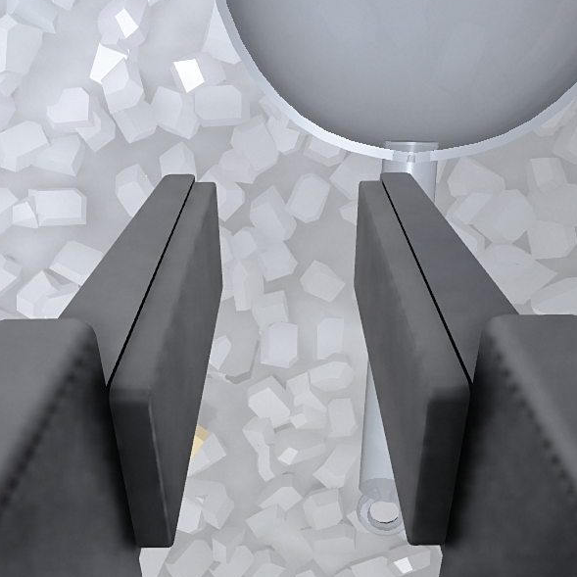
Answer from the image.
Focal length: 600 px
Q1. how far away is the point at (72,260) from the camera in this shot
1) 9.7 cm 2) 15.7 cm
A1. 2

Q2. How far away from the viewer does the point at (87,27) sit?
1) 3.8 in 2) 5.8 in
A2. 2

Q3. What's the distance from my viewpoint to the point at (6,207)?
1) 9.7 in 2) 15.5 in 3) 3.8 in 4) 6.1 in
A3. 4

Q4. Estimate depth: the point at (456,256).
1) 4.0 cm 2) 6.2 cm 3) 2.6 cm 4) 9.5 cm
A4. 2

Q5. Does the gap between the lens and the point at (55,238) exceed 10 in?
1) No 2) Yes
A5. 1

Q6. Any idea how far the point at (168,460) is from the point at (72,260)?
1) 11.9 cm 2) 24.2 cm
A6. 1

